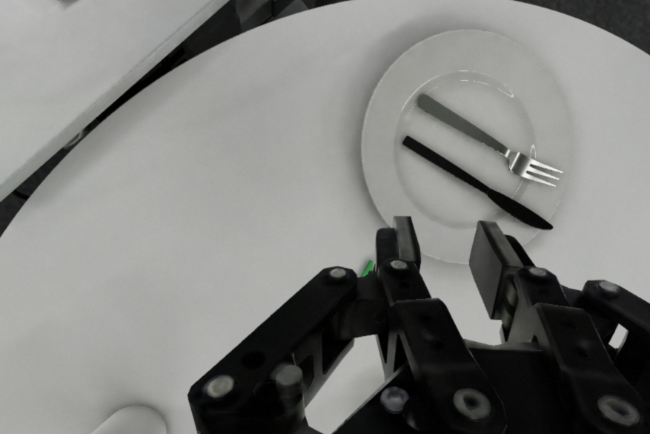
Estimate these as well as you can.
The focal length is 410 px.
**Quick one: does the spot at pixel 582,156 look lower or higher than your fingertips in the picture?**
In the picture, the spot at pixel 582,156 appears higher than the fingertips.

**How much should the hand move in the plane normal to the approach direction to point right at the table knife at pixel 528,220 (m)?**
It's 0.160 metres to the right and 0.124 metres down in the gripper's frame.

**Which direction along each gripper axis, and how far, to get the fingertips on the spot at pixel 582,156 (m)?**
Measured from the fingertips in gripper coordinates, the spot at pixel 582,156 lies 0.243 metres to the right, 0.071 metres down and 0.366 metres forward.

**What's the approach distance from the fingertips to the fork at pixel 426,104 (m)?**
The fork is 0.326 metres ahead.

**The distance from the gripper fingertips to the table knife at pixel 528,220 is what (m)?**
My estimate: 0.352 metres.

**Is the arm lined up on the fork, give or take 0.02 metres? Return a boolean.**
False

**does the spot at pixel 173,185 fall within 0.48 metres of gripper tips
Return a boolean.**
True

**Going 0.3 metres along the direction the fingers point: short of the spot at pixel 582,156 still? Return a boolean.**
True

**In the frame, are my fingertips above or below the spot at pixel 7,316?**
The fingertips appear above the spot at pixel 7,316 in the frame.

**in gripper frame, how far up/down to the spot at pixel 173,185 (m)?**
For the arm to point straight at the spot at pixel 173,185, its up/down shift in the tool frame is 0.070 metres down.

